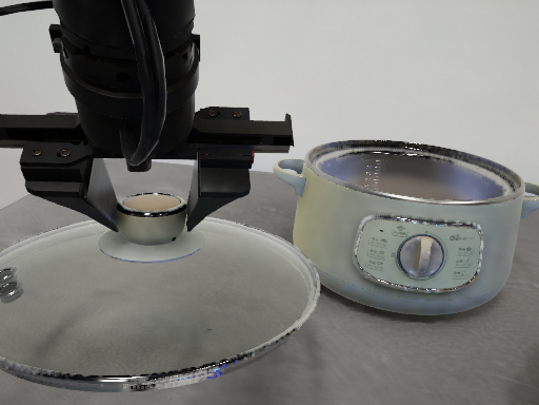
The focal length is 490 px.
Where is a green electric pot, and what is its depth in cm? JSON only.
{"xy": [374, 252], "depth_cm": 45.7}
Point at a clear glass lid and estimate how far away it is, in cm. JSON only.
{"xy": [68, 295], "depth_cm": 27.0}
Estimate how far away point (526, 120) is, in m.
0.865
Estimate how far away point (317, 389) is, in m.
0.396
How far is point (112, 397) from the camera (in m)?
0.376
